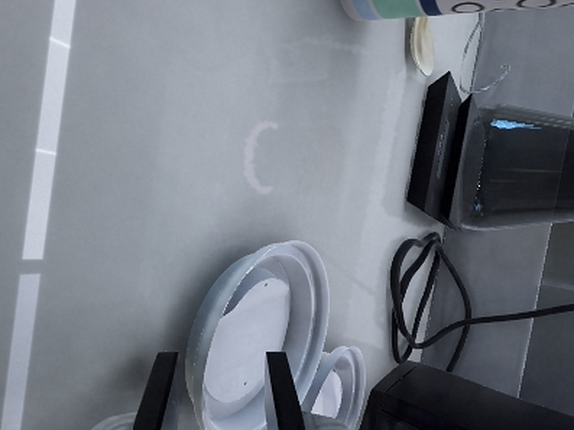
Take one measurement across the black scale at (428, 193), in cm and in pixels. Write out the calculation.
Real size ≈ 13.0 cm
Edges: (437, 219), (446, 72)
Apparent size = √((446 - 437)² + (219 - 72)²) = 147 px
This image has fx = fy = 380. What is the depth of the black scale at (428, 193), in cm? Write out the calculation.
Distance = focal length · real size / apparent size = 380 · 13.0 / 147 = 33.6 cm
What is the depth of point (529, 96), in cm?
43.4
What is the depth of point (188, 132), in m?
0.129
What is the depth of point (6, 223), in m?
0.090
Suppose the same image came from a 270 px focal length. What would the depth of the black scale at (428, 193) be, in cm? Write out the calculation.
Distance = focal length · real size / apparent size = 270 · 13.0 / 147 = 23.9 cm
